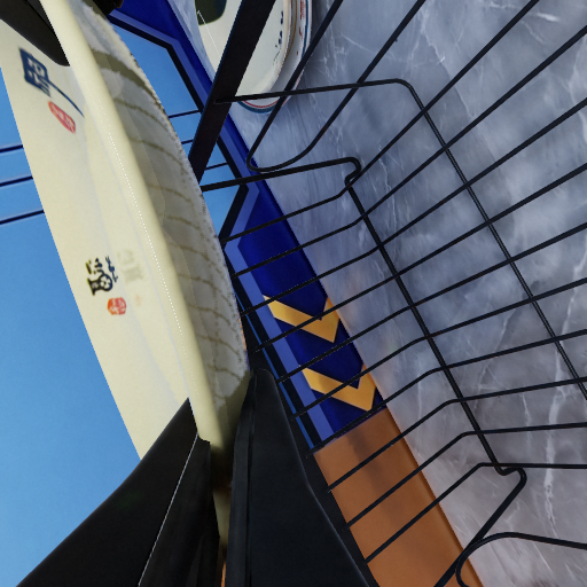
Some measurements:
Tell me which of the black dish rack @ column 203, row 149 and point column 20, row 555 sits nearer to the lens. the black dish rack @ column 203, row 149
Point column 407, row 38 is how far from the black dish rack @ column 203, row 149? 15.5 cm
Camera-to-point column 21, row 235 range? 45.0 cm
Which is the far one, point column 407, row 38 or point column 494, row 446? point column 494, row 446
What's the distance to point column 476, row 345 from the camera position? 36.6 cm
how far apart point column 494, row 72 and point column 494, row 446 27.5 cm
